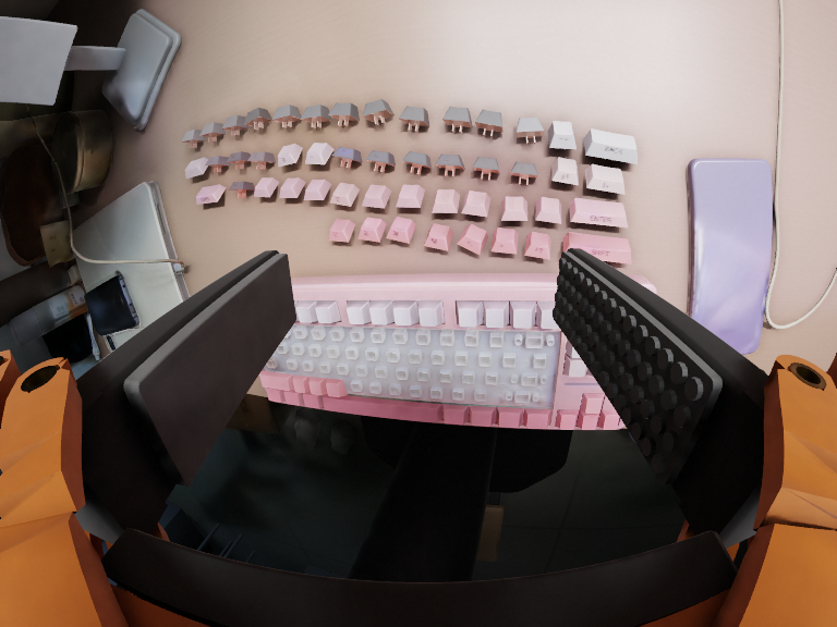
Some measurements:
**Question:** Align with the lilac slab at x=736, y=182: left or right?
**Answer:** right

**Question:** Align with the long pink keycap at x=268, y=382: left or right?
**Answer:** left

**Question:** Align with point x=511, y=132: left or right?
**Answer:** right

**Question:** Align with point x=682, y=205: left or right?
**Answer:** right

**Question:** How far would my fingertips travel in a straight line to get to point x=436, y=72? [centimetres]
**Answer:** 19.6

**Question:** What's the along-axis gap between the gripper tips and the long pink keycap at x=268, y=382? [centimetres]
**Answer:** 18.0

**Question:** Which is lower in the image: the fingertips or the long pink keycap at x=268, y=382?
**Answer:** the long pink keycap at x=268, y=382

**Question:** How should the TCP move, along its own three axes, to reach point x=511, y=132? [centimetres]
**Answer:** right: 6.1 / up: 5.5 / forward: 15.6

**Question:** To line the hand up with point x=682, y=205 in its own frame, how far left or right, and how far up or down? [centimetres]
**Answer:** right: 19.1 / up: 1.9

